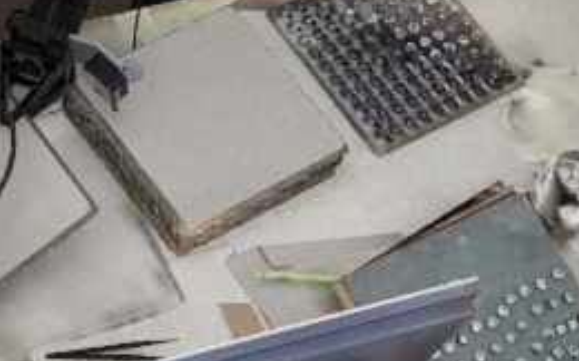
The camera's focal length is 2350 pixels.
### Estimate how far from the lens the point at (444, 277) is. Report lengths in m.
2.44

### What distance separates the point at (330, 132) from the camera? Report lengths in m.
2.49

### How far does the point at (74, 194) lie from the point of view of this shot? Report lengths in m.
2.32

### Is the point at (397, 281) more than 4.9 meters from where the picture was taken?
No.

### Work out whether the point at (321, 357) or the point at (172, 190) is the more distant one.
point at (172, 190)

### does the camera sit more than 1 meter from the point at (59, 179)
Yes.

